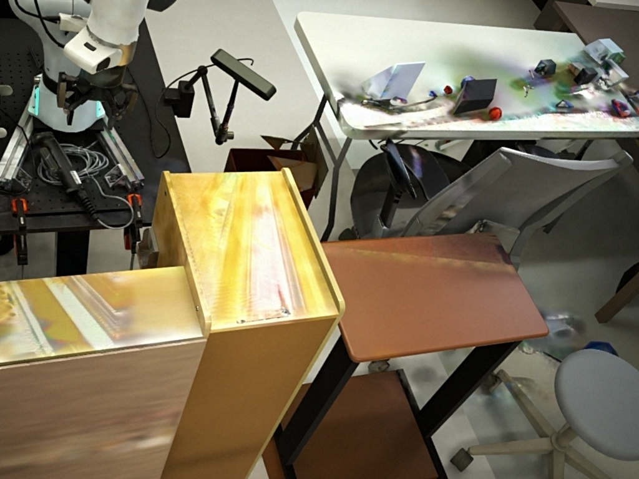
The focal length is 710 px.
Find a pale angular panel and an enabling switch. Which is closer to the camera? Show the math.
Pale angular panel: pixel (408, 75), depth: about 226.6 cm
Enabling switch: pixel (48, 151), depth: about 172.4 cm
Depths: 172.4 < 226.6
Closer to the camera: enabling switch
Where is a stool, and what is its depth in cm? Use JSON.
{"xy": [610, 404], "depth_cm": 216.8}
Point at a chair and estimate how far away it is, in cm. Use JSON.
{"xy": [518, 203], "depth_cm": 205.0}
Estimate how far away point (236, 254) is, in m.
1.405
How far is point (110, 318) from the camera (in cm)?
125.4
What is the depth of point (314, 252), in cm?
146.8
